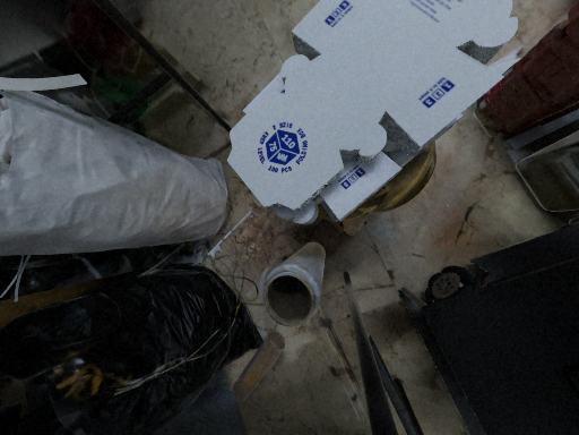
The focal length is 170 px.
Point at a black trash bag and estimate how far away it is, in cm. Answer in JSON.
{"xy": [80, 333], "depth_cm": 40.9}
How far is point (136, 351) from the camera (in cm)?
51.1
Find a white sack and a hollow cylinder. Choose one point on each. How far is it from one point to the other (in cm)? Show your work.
White sack: pixel (58, 197), depth ≈ 37.2 cm
Hollow cylinder: pixel (302, 288), depth ≈ 45.8 cm
Gap across the image ≈ 58.0 cm
Depth gap = 45.8 - 37.2 = 8.6 cm
Straight-line distance = sqrt(gap across the image^2 + depth gap^2) = sqrt(58.0^2 + 8.6^2) = 58.6 cm
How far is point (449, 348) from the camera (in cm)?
42.2
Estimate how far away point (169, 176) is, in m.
0.603
